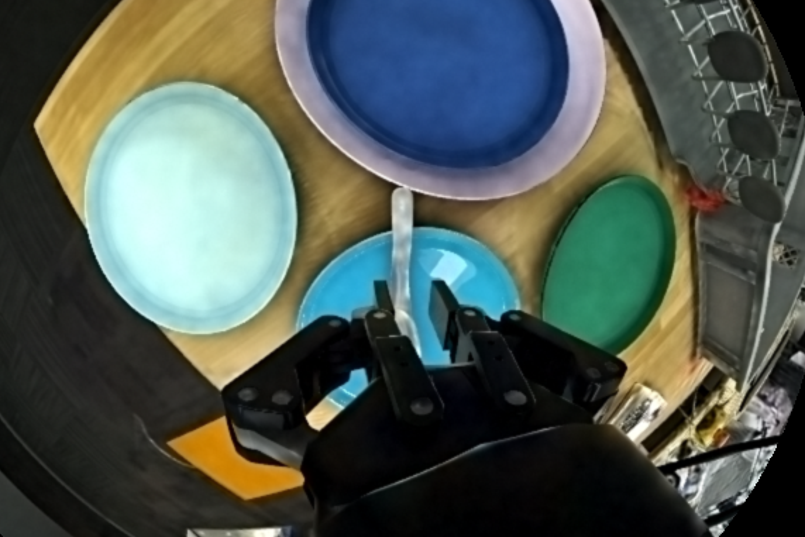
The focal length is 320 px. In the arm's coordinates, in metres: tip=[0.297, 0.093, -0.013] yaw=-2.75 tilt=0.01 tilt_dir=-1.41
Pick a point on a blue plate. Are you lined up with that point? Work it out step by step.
Blue plate: pixel (384, 11)
Spot straight below the gripper: (396, 267)
Error right in the picture ≈ -0.011 m
Error up in the picture ≈ 0.179 m
Picture right, in the arm's axes = (cos(yaw), sin(yaw)) = (cos(-2.75), sin(-2.75)) = (-0.924, -0.382)
Picture up, in the arm's axes = (-sin(yaw), cos(yaw)) = (0.382, -0.924)
Move = error right × picture right + error up × picture up = -0.011 × (-0.924, -0.382) + 0.179 × (0.382, -0.924) = (0.079, -0.161) m
New position = tip + move = (0.297, 0.093) + (0.079, -0.161) = (0.376, -0.068) m
Distance to move = √(0.079² + (-0.161)²) = 0.179 m
Lined up (within 0.02 m)? 0.179 ≥ 0.02, so no
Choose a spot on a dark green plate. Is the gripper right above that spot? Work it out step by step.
Dark green plate: pixel (608, 271)
Spot straight below the gripper: (396, 267)
Error right in the picture ≈ 0.203 m
Error up in the picture ≈ -0.009 m
Picture right, in the arm's axes = (cos(yaw), sin(yaw)) = (cos(-2.75), sin(-2.75)) = (-0.924, -0.382)
Picture up, in the arm's axes = (-sin(yaw), cos(yaw)) = (0.382, -0.924)
Move = error right × picture right + error up × picture up = 0.203 × (-0.924, -0.382) + (-0.009) × (0.382, -0.924) = (-0.191, -0.069) m
New position = tip + move = (0.297, 0.093) + (-0.191, -0.069) = (0.106, 0.024) m
Distance to move = √((-0.191)² + (-0.069)²) = 0.203 m
Lined up (within 0.02 m)? 0.203 ≥ 0.02, so no
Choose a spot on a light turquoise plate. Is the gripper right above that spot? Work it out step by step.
Light turquoise plate: pixel (168, 210)
Spot straight below the gripper: (396, 267)
Error right in the picture ≈ -0.169 m
Error up in the picture ≈ 0.041 m
Picture right, in the arm's axes = (cos(yaw), sin(yaw)) = (cos(-2.75), sin(-2.75)) = (-0.924, -0.382)
Picture up, in the arm's axes = (-sin(yaw), cos(yaw)) = (0.382, -0.924)
Move = error right × picture right + error up × picture up = -0.169 × (-0.924, -0.382) + 0.041 × (0.382, -0.924) = (0.172, 0.027) m
New position = tip + move = (0.297, 0.093) + (0.172, 0.027) = (0.469, 0.120) m
Distance to move = √(0.172² + 0.027²) = 0.174 m
Lined up (within 0.02 m)? 0.174 ≥ 0.02, so no
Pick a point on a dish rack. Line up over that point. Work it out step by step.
Dish rack: pixel (676, 82)
Spot straight below the gripper: (396, 267)
Error right in the picture ≈ 0.271 m
Error up in the picture ≈ 0.180 m
Picture right, in the arm's axes = (cos(yaw), sin(yaw)) = (cos(-2.75), sin(-2.75)) = (-0.924, -0.382)
Picture up, in the arm's axes = (-sin(yaw), cos(yaw)) = (0.382, -0.924)
Move = error right × picture right + error up × picture up = 0.271 × (-0.924, -0.382) + 0.180 × (0.382, -0.924) = (-0.182, -0.270) m
New position = tip + move = (0.297, 0.093) + (-0.182, -0.270) = (0.115, -0.177) m
Distance to move = √((-0.182)² + (-0.270)²) = 0.326 m
Lined up before the move (within 0.02 m)? 0.326 ≥ 0.02, so no
